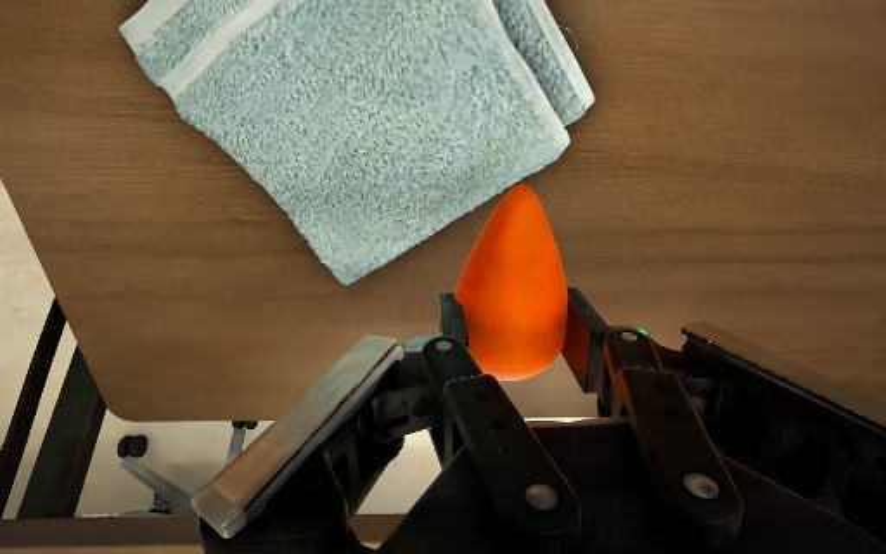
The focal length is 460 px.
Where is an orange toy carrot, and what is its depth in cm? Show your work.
Location: (521, 264)
Edge pixels: (455, 299), (563, 270)
Span in the image = √((563 − 455)² + (299 − 270)²) = 112 px
True span ≈ 3.7 cm
Distance from the camera = focal length × true span ÷ span in the image = 460 × 3.7 ÷ 112 = 15.2 cm
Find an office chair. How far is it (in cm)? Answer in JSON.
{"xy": [182, 502], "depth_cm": 127.0}
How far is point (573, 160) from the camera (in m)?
0.27
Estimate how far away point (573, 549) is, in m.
0.07
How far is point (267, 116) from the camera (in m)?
0.23
